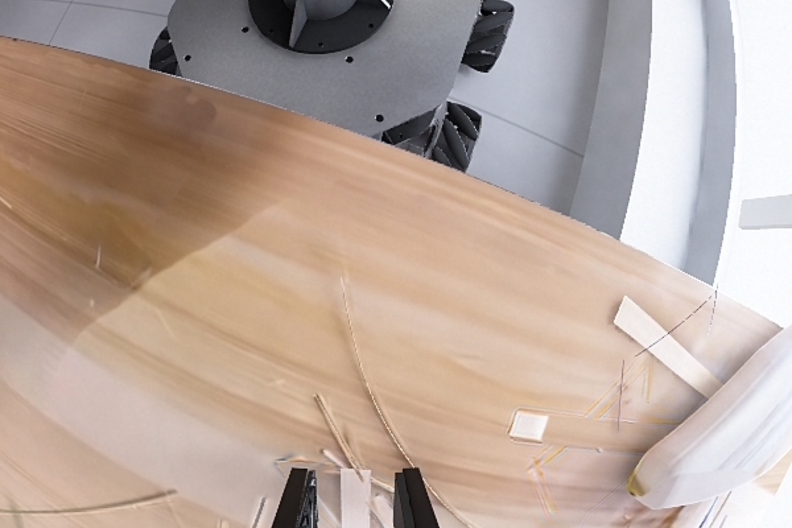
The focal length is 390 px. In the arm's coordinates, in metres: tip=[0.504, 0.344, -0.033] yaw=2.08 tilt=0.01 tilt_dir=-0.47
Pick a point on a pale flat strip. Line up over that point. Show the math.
Pale flat strip: at (351, 522)
Spot straight below the gripper: (355, 481)
Error right in the image ~ -0.002 m
Error up in the image ~ -0.025 m
Image right, in the arm's axes = (cos(yaw), sin(yaw)) = (cos(2.08), sin(2.08)) = (-0.487, 0.873)
Image up, in the arm's axes = (-sin(yaw), cos(yaw)) = (-0.873, -0.487)
Move = error right * image right + error up * image up = -0.002 * (-0.487, 0.873) + (-0.025) * (-0.873, -0.487) = (0.023, 0.010) m
Target = tip + move = (0.504, 0.344) + (0.023, 0.010) = (0.527, 0.354) m
Distance to move = sqrt(0.023**2 + 0.010**2) = 0.025 m
Lined up already (within 0.02 m)? 0.025 >= 0.02, so no
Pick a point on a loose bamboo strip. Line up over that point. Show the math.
Loose bamboo strip: at (636, 329)
Spot straight below the gripper: (355, 481)
Error right in the image ~ 0.130 m
Error up in the image ~ 0.061 m
Image right, in the arm's axes = (cos(yaw), sin(yaw)) = (cos(2.08), sin(2.08)) = (-0.487, 0.873)
Image up, in the arm's axes = (-sin(yaw), cos(yaw)) = (-0.873, -0.487)
Move = error right * image right + error up * image up = 0.130 * (-0.487, 0.873) + 0.061 * (-0.873, -0.487) = (-0.117, 0.084) m
Target = tip + move = (0.504, 0.344) + (-0.117, 0.084) = (0.387, 0.428) m
Distance to move = sqrt((-0.117)**2 + 0.084**2) = 0.144 m
Lined up already (within 0.02 m)? 0.144 >= 0.02, so no
